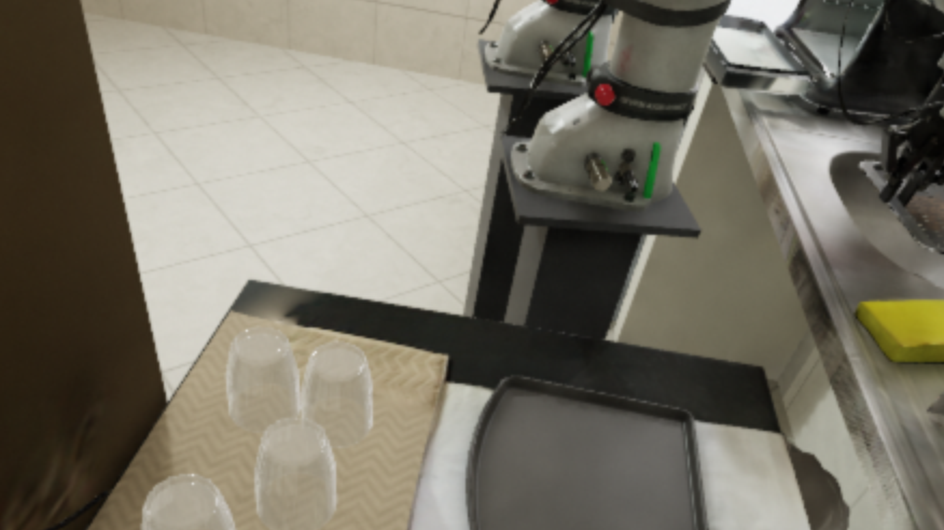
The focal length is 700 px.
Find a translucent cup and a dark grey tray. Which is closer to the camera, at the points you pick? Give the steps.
Translucent cup: at (195, 520), depth ≈ 54.5 cm
Dark grey tray: at (617, 492), depth ≈ 73.2 cm
Compare the depths: 54.5 < 73.2
Closer to the camera: translucent cup
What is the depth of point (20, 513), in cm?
54.7
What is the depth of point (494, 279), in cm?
150.0
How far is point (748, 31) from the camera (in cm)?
140.4
